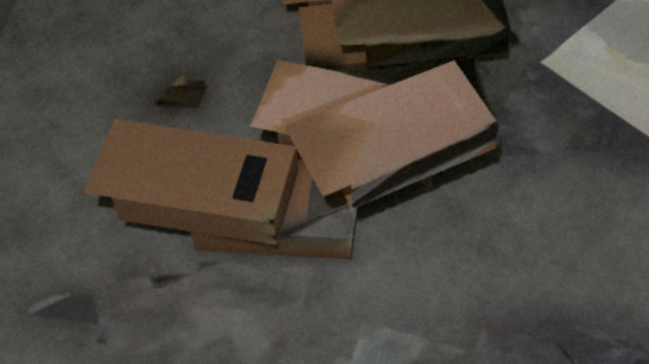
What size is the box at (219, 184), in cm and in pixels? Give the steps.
Actual size ~ 27.8 cm
Endpoints: (95, 165), (291, 196)
Size in pixels = sqrt((291 - 95)**2 + (196 - 165)**2) = 198 px
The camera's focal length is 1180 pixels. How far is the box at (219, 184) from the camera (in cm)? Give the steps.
Distance from the camera = focal length * actual size / size in pixels = 1180 * 27.8 / 198 = 165.7 cm
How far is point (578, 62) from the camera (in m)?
1.955
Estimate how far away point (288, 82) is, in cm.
176.0
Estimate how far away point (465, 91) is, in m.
1.687
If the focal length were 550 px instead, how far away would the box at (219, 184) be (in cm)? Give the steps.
Distance from the camera = focal length * actual size / size in pixels = 550 * 27.8 / 198 = 77.2 cm
